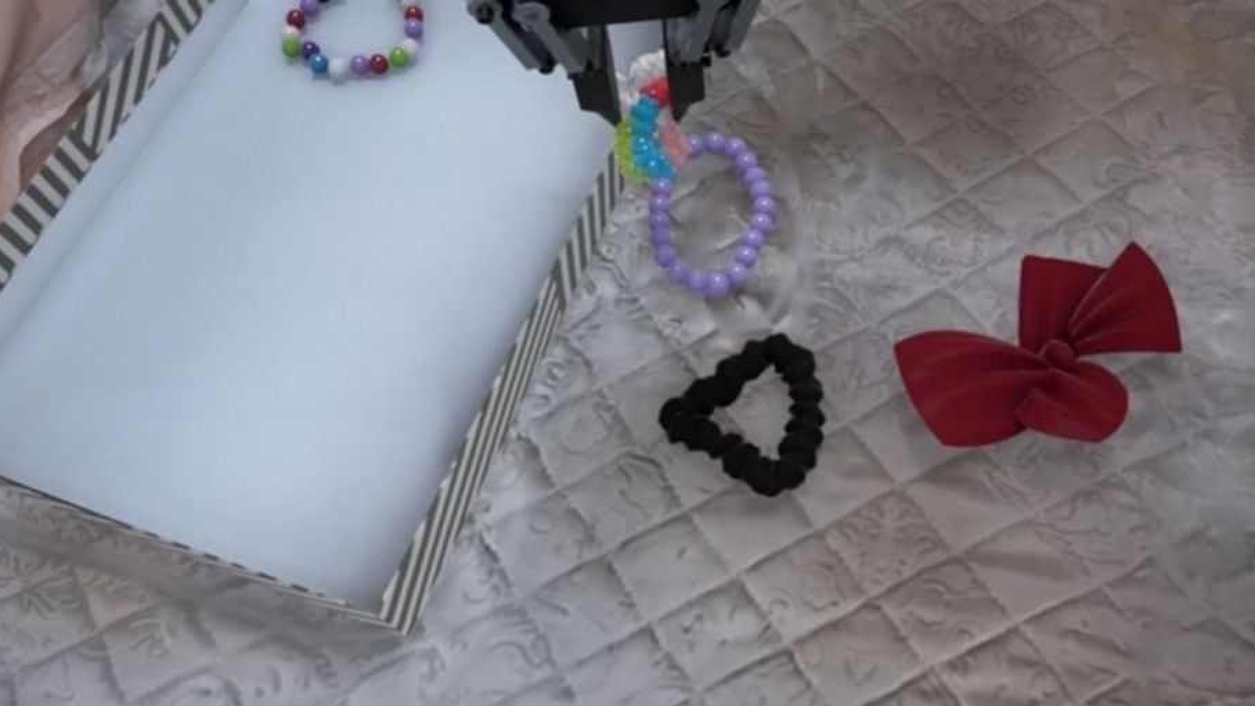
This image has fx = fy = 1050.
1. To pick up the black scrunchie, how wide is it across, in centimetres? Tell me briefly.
About 5 cm.
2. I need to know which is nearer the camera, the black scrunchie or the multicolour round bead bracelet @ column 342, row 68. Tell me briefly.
It's the black scrunchie.
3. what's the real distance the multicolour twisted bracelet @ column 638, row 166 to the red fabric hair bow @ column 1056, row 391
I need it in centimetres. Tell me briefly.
Around 18 cm.
